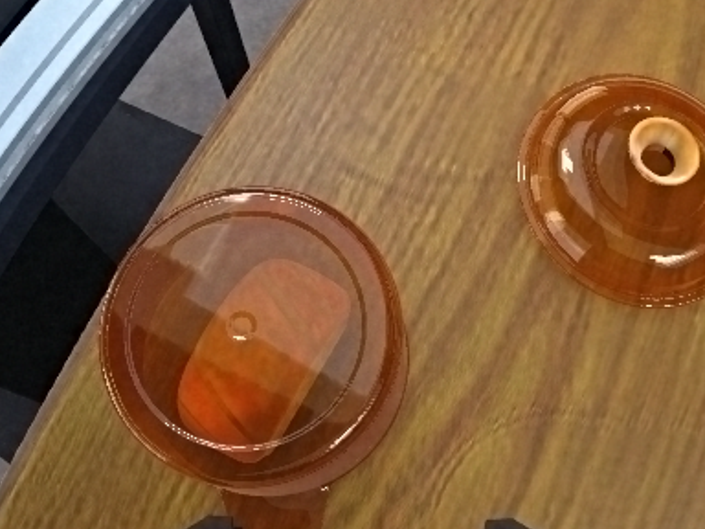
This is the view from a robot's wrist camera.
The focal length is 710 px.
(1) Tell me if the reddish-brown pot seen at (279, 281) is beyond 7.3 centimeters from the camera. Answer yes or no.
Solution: yes
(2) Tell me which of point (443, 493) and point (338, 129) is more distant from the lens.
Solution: point (338, 129)
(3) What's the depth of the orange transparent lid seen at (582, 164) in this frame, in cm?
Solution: 21.0 centimeters
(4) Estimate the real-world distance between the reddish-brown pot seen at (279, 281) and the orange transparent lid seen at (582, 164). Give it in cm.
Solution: 10.1 centimeters
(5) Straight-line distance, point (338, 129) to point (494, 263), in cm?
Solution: 7.1 centimeters
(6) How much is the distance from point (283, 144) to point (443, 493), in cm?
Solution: 12.6 centimeters
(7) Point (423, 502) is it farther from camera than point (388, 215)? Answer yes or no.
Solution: no
